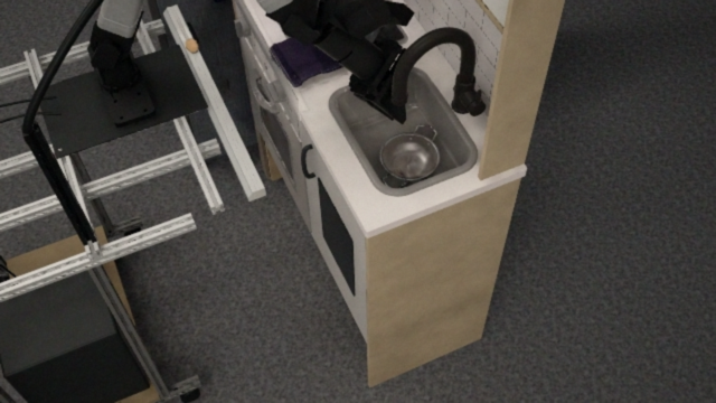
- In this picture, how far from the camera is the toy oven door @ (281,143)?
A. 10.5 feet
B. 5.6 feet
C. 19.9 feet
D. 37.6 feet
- B
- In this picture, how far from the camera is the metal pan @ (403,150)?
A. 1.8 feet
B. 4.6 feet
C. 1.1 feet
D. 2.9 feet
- B
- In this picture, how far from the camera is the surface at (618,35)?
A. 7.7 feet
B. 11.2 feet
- A
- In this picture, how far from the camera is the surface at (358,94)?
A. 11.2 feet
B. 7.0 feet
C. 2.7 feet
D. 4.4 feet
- D
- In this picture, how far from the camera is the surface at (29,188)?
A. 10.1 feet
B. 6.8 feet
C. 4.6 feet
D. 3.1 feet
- B
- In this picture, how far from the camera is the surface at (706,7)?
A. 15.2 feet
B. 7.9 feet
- B
